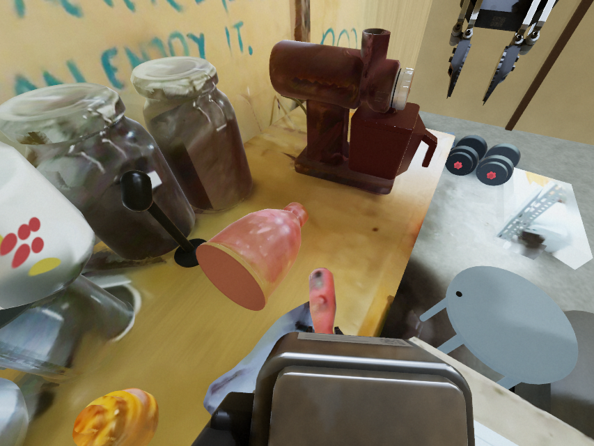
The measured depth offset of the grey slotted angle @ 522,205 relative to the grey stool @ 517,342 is 59.5 cm.
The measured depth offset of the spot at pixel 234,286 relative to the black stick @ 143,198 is 6.2 cm.
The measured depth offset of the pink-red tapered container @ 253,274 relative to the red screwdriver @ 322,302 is 7.2 cm.
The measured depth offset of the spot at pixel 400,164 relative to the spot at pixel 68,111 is 16.5 cm.
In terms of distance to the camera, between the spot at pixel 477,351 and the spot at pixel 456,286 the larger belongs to the spot at pixel 456,286.
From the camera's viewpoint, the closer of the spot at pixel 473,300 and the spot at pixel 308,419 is the spot at pixel 308,419.
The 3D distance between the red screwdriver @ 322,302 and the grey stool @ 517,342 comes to 66.8 cm.
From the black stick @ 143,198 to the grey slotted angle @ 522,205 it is 156.6 cm.
